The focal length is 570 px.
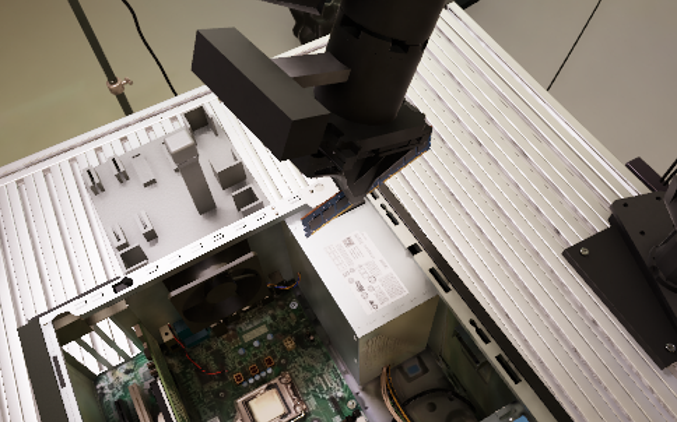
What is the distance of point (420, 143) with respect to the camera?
1.301ft

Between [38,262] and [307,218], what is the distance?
1.582ft

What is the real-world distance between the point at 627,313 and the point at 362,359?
314 mm

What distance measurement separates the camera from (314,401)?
593 millimetres

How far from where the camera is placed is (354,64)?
33.0 cm

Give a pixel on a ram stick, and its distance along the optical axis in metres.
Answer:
(337,206), 0.450 metres

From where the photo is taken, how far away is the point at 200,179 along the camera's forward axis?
0.690 metres

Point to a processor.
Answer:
(266,410)

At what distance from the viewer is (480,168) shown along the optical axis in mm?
777

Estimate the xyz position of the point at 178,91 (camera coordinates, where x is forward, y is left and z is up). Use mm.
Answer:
(2033, 581, 433)

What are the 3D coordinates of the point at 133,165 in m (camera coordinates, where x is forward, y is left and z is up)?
(0.781, 0.288, 0.064)

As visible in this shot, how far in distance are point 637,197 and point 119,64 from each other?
192.8 centimetres

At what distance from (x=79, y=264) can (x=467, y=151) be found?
542 millimetres

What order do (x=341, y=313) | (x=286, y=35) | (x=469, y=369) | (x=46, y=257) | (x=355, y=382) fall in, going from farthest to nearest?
(x=286, y=35) → (x=46, y=257) → (x=355, y=382) → (x=469, y=369) → (x=341, y=313)

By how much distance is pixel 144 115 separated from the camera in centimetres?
85.5

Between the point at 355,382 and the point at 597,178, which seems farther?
the point at 597,178

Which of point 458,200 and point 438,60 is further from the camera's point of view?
point 438,60

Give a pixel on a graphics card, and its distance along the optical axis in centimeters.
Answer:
(168,394), 52.8 centimeters

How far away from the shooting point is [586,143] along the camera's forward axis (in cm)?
79.7

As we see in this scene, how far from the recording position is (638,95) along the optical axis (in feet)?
6.344
